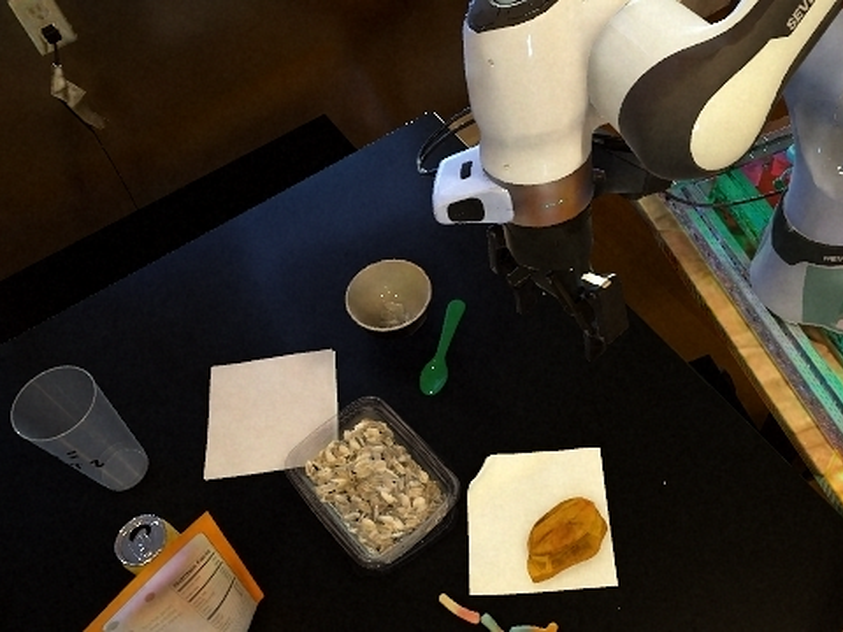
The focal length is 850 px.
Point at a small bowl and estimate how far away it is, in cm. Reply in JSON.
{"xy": [360, 297], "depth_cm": 114.3}
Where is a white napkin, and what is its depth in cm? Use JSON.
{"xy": [267, 423], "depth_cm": 108.6}
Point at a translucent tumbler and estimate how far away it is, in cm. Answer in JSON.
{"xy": [64, 401], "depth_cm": 99.0}
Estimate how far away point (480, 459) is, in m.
1.034
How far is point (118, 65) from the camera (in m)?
1.663
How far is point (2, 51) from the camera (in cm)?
152.2
